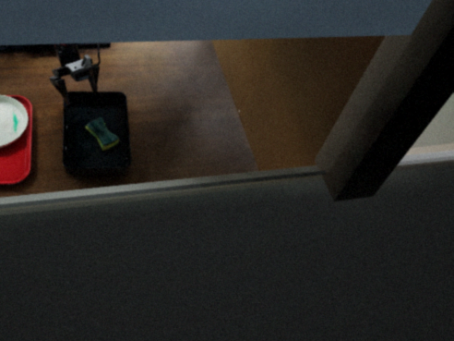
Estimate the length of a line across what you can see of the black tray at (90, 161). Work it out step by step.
Real size ≈ 18.5 cm
Edge pixels: (62, 133), (128, 133)
Size in pixels = 128 - 62 = 66 px
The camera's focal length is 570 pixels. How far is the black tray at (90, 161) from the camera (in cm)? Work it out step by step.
Distance from the camera = focal length × real size / size in pixels = 570 × 18.5 / 66 = 159.8 cm
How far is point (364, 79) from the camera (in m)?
1.00
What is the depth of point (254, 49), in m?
1.61
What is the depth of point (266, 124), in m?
1.56
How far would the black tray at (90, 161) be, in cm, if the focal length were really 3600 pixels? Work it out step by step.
Distance from the camera = focal length × real size / size in pixels = 3600 × 18.5 / 66 = 1009.1 cm
